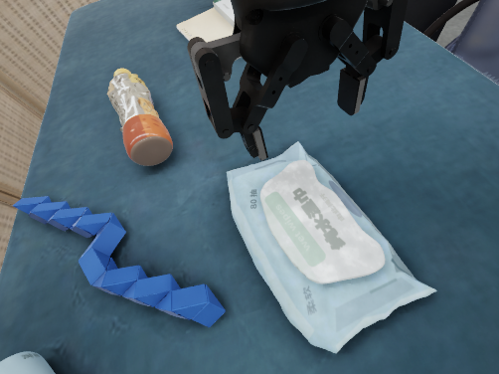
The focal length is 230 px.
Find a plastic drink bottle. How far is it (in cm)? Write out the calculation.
Pixel: (142, 148)
Edges: (121, 125), (157, 112)
Size in pixels = √((157 - 121)² + (125 - 112)²) = 38 px
True size ≈ 5.4 cm
Distance from the camera = focal length · true size / size in pixels = 230 · 5.4 / 38 = 32.7 cm
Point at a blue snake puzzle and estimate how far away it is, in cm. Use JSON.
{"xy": [187, 305], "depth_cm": 21.2}
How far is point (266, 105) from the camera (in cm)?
15.4
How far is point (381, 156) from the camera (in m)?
0.289
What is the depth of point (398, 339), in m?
0.199
